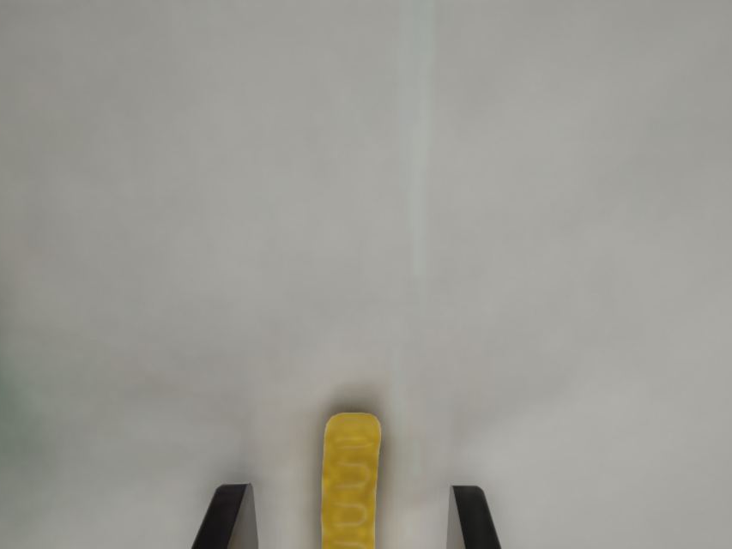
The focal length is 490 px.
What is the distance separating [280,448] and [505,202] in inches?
2.97

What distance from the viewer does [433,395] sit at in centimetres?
11.3

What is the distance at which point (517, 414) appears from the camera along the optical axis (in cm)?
11.4

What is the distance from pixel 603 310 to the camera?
107 millimetres

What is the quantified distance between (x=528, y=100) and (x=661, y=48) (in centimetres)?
2.6

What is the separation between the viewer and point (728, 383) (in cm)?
11.1

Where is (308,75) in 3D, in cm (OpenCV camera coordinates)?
(-1.1, -3.8, 9.5)

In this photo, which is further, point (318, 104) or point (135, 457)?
point (135, 457)

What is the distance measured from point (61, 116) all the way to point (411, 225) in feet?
0.236

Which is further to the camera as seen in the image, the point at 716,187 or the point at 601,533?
the point at 601,533

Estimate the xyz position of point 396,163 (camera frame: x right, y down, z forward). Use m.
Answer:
(0.006, -0.022, 0.099)

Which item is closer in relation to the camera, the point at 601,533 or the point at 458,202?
the point at 458,202

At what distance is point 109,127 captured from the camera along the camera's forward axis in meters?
0.098

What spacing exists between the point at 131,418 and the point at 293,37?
0.090m

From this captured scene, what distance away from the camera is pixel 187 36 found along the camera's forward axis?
9.3 centimetres

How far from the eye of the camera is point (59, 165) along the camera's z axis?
3.92 inches

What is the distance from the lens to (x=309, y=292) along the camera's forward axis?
10.6 cm
